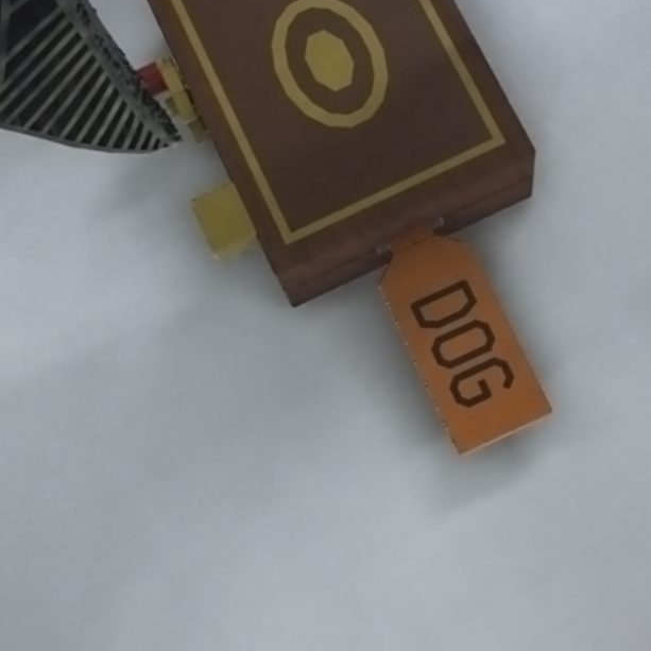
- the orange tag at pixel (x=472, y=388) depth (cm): 29.0
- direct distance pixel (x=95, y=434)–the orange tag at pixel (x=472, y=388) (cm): 8.8
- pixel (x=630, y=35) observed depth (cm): 32.1
